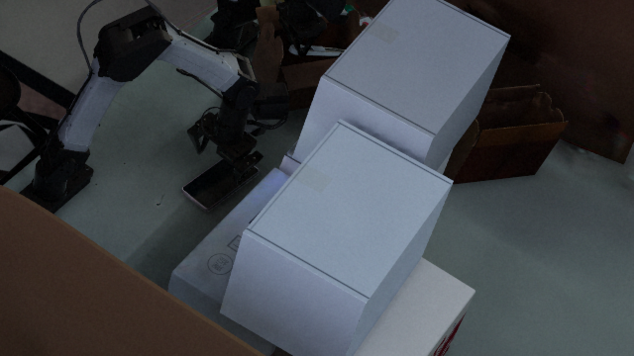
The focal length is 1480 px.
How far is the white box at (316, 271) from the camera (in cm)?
257.2
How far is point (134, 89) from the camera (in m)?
3.112
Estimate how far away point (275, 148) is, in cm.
308.6
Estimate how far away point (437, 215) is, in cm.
259.6
